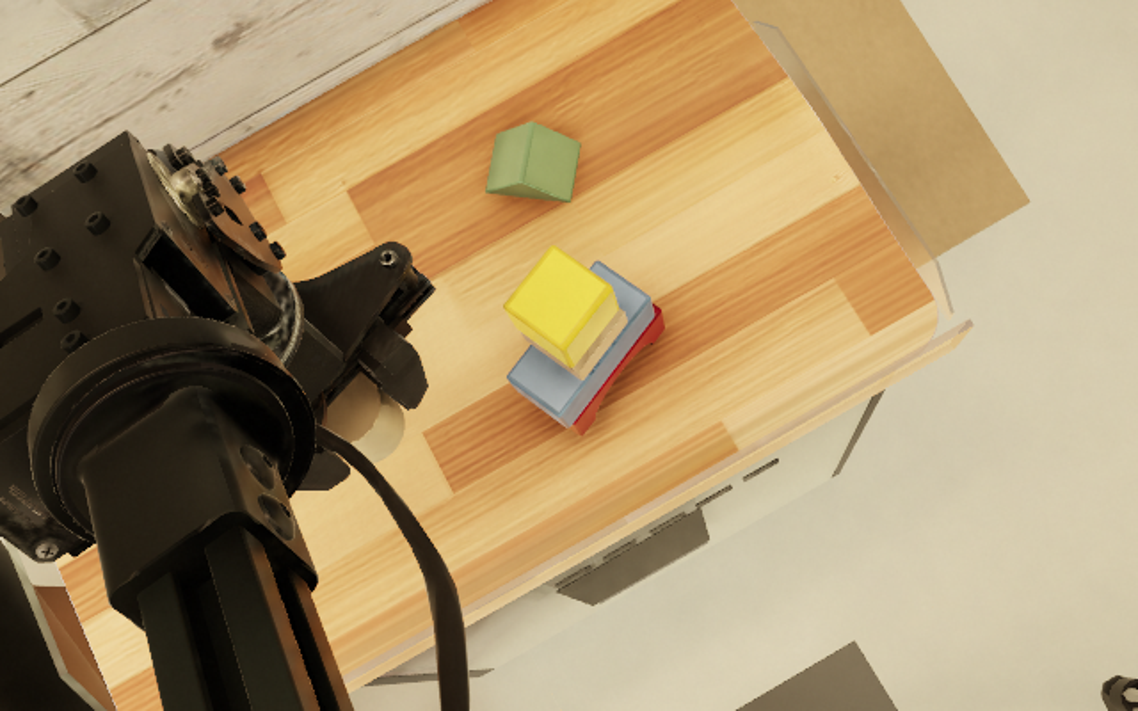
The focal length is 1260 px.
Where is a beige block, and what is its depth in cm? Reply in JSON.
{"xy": [578, 370], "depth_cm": 47.4}
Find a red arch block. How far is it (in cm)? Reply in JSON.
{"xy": [642, 340], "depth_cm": 52.4}
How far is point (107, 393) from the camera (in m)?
0.208
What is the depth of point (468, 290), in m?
0.564
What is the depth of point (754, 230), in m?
0.553
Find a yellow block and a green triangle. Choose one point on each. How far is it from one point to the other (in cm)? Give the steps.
Yellow block: at (562, 324), depth ≈ 44.8 cm
Green triangle: at (532, 171), depth ≈ 55.4 cm
Offset in the image plane ≈ 7.1 cm
Depth offset = 55.4 − 44.8 = 10.6 cm
Distance = √(offset in the image plane² + depth offset²) = √(7.1² + 10.6²) = 12.8 cm
